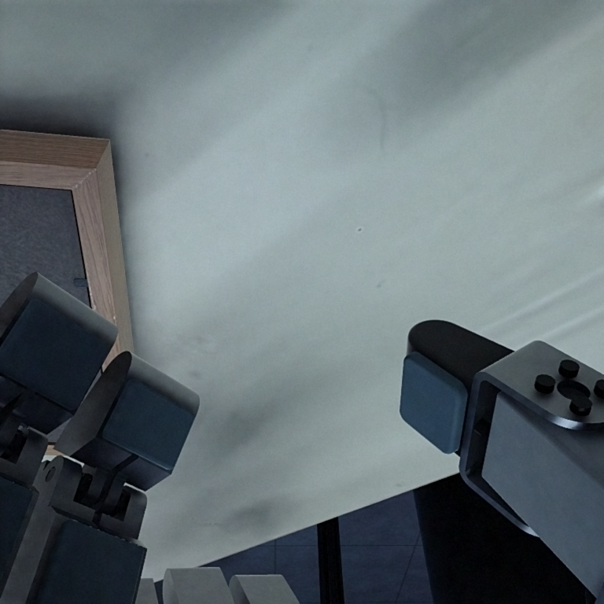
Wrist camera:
Q1. Compute the depth of point (421, 294) in camera coordinates.
A1. Around 272 mm

Q2. Work out how far point (410, 258) is from point (421, 294).
A2. Around 23 mm

Q3. What's the depth of point (216, 163) in this frame?
A3. Around 225 mm

Q4. Tell me by how much point (380, 396) is farther from the camera than point (410, 258).
A4. Around 64 mm

Q5. Point (495, 57) — depth?
A5. Around 201 mm

Q6. what is distance of point (115, 577) to the camera
A6. Around 135 mm

